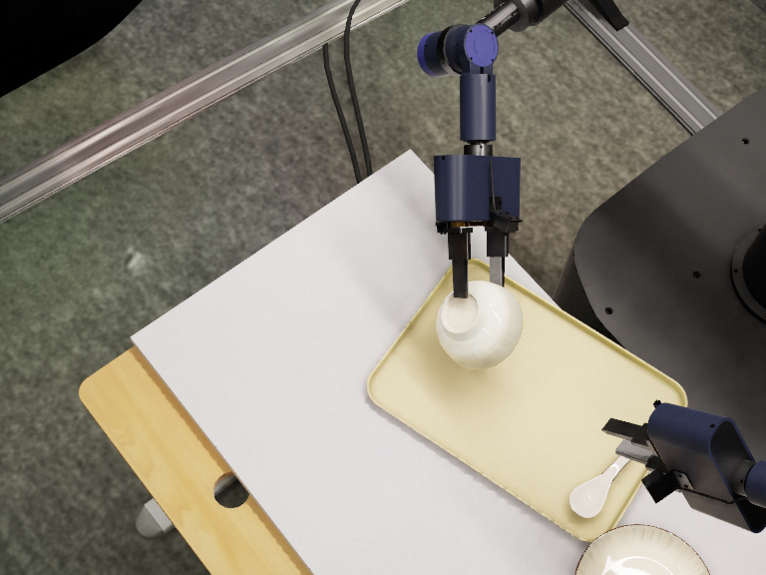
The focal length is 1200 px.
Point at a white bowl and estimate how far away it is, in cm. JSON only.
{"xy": [489, 317], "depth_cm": 152.3}
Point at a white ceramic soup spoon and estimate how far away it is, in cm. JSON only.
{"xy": [588, 499], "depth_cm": 156.7}
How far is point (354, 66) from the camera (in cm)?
258.7
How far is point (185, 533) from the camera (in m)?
1.55
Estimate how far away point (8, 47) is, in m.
2.32
